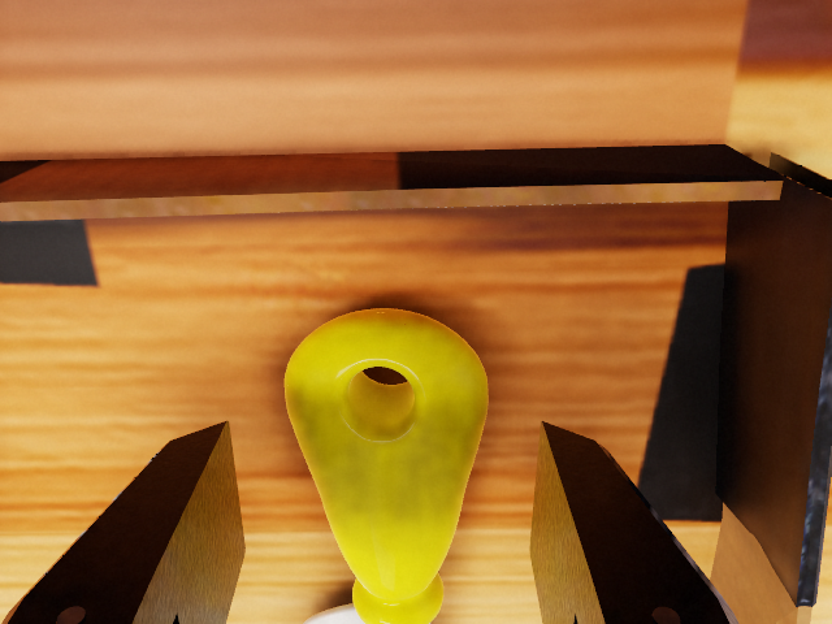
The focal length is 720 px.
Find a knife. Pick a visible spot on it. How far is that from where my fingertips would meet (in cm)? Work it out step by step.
Where the fingertips would meet: at (386, 488), depth: about 11.0 cm
Knife: at (428, 446), depth: about 10.9 cm
Forward = object depth - fingertip depth = 10.9 - 11.0 = -0.1 cm
Right of the fingertips: about 0.6 cm
Down from the fingertips: about -0.7 cm
Straight-line distance = sqrt(forward^2 + right^2 + down^2) = sqrt((-0.1)^2 + 0.6^2 + (-0.7)^2) = 0.9 cm
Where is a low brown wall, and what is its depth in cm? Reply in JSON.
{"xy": [63, 190], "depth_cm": 9.1}
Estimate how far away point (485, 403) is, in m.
0.111
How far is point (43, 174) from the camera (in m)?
0.098
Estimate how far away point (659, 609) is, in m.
0.070
